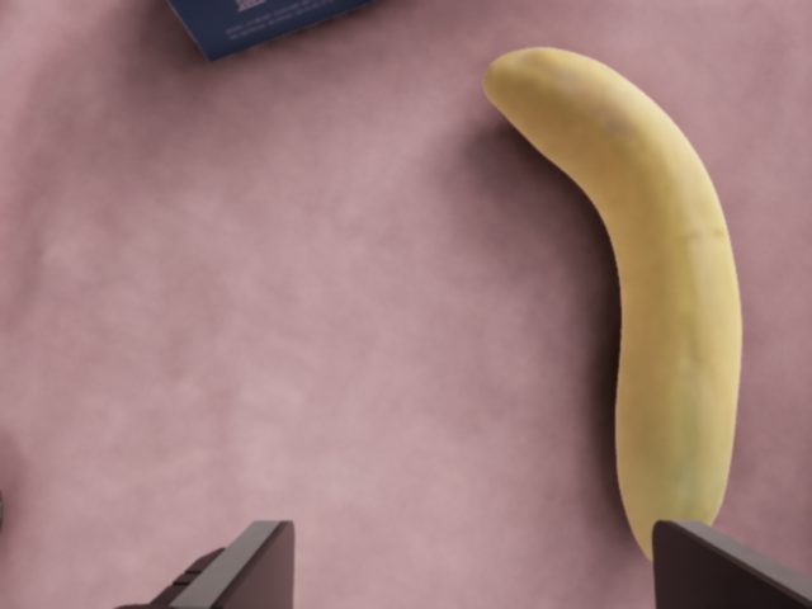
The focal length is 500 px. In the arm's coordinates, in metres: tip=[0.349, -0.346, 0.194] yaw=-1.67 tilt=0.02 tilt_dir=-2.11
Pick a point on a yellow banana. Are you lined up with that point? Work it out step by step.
Yellow banana: at (599, 135)
Going straight down, the gripper lands at: (433, 465)
Offset right in the picture ~ 0.055 m
Offset up in the picture ~ 0.117 m
Picture right, in the arm's axes = (cos(yaw), sin(yaw)) = (cos(-1.67), sin(-1.67)) = (-0.099, -0.995)
Picture up, in the arm's axes = (-sin(yaw), cos(yaw)) = (0.995, -0.099)
Move = offset right * picture right + offset up * picture up = 0.055 * (-0.099, -0.995) + 0.117 * (0.995, -0.099) = (0.111, -0.066) m
New position = tip + move = (0.349, -0.346) + (0.111, -0.066) = (0.460, -0.412) m
Length of the move = sqrt(0.111**2 + (-0.066)**2) = 0.129 m
Lined up (within 0.02 m)? 0.129 >= 0.02, so no
